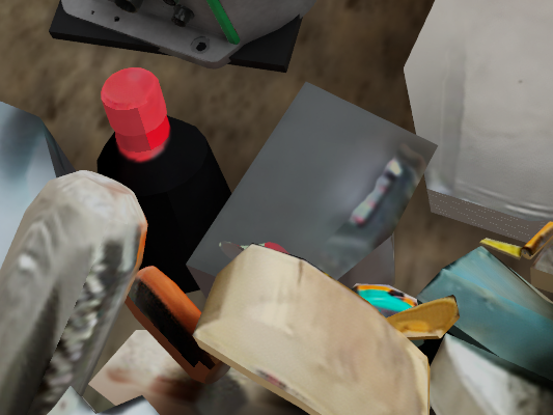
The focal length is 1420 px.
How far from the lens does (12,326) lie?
84.4 cm

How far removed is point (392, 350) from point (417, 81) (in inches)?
11.77

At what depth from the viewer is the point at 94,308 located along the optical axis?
848 mm

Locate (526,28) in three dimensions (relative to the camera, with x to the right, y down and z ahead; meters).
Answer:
(0.186, -0.133, 1.058)

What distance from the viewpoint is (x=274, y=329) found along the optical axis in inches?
32.56

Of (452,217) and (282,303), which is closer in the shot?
(282,303)

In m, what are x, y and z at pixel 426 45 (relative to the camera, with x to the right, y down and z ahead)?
(0.113, -0.122, 1.067)

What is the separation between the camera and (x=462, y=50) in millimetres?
1060

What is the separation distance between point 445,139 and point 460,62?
2.54 inches

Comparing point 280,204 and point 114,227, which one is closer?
point 114,227

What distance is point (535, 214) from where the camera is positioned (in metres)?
0.99

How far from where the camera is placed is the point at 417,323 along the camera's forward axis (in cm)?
82.5

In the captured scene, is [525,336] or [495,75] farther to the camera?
[495,75]

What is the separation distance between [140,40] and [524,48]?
309 mm

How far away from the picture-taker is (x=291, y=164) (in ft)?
3.22

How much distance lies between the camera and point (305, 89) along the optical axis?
100.5 centimetres

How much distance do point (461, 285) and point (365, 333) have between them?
92 mm
